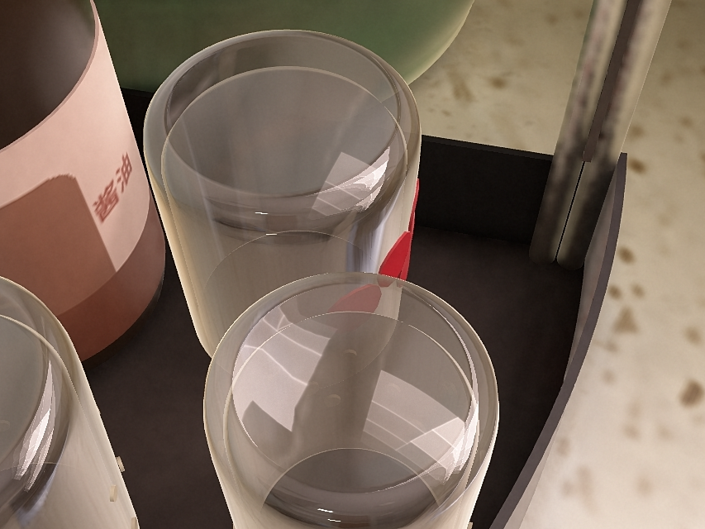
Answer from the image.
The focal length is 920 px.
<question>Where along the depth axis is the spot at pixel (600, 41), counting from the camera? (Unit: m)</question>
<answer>~0.179 metres</answer>
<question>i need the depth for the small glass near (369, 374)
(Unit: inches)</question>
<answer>~5.6 inches</answer>
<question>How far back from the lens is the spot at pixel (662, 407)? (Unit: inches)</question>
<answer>~8.8 inches</answer>
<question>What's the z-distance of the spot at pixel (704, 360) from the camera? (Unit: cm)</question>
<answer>~23.1 centimetres</answer>
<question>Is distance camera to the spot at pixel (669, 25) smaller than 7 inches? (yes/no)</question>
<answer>no</answer>
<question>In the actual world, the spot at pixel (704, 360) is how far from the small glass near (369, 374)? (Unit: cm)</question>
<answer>~12.3 centimetres</answer>
